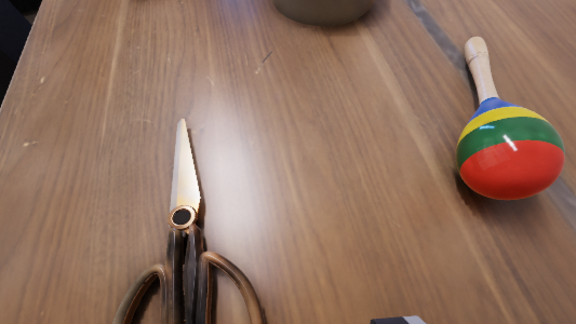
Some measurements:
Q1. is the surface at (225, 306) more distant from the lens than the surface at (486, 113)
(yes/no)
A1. no

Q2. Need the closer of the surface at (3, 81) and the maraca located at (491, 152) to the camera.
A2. the maraca located at (491, 152)

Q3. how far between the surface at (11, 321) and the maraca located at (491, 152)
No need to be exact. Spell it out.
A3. thirty-four centimetres

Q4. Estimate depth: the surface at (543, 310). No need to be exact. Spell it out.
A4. fifteen centimetres

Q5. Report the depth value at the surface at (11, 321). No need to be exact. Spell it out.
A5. fifteen centimetres

